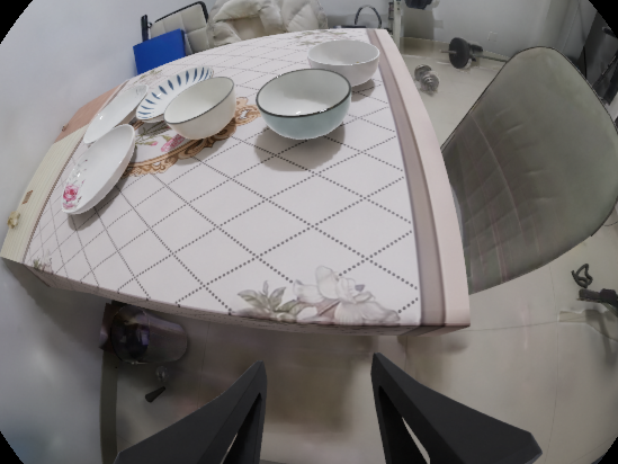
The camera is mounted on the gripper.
Estimate the camera's range to the white plate at pixel (74, 198). (Unit: meters)

0.342 m

Estimate the camera's range to the chair at pixel (561, 179). (Unit: meters)

0.250 m

Estimate the camera's range to the bowl at pixel (305, 98). (Unit: meters)

0.328 m

Estimate the camera's range to point (196, 112). (Unit: meters)

0.362 m

